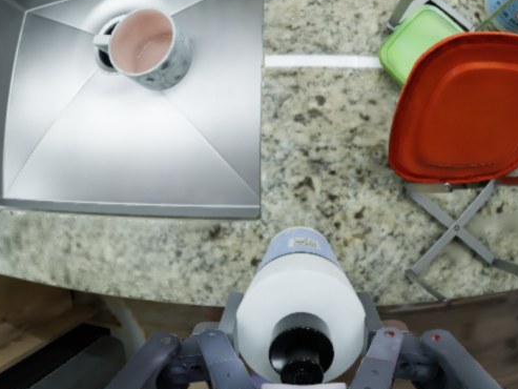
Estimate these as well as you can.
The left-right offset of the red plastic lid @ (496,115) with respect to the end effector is 16 cm right.
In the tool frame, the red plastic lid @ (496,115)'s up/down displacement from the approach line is 10 cm up.
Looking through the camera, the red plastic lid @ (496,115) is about 25 cm away.
